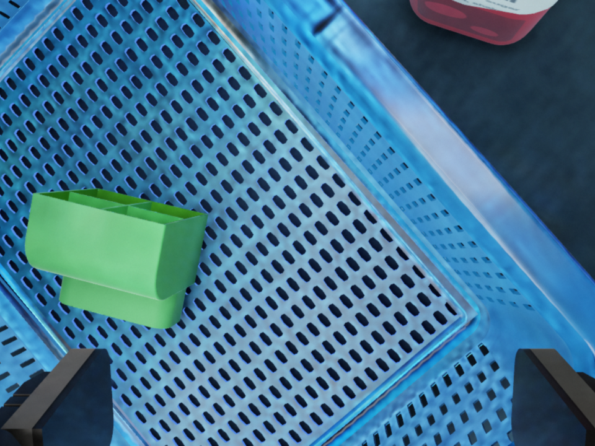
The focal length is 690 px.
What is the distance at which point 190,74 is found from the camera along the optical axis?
35.4 centimetres

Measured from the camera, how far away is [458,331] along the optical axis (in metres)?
0.344

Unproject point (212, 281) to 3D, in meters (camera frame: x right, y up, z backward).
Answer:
(-0.044, -0.030, -0.361)

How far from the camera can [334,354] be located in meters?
0.354

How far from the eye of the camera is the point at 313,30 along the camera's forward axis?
9.57 inches

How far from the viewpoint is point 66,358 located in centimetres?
13.7

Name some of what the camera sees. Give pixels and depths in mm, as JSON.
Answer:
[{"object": "green compartment box", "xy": [80, 229], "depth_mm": 303}, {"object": "blue basket", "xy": [453, 178], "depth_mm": 239}]

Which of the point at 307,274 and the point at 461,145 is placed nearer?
the point at 461,145

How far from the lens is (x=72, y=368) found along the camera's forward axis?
5.21 inches

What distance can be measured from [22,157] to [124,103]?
0.068 meters

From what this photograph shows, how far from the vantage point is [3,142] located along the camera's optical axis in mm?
374

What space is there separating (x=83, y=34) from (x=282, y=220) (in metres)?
0.142

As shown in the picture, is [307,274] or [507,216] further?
[307,274]

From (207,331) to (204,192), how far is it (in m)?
0.075

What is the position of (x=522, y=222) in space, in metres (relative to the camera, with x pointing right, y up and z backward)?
(0.076, 0.000, -0.236)

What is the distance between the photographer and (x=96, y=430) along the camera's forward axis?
138 mm

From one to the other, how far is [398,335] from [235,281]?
0.089 m
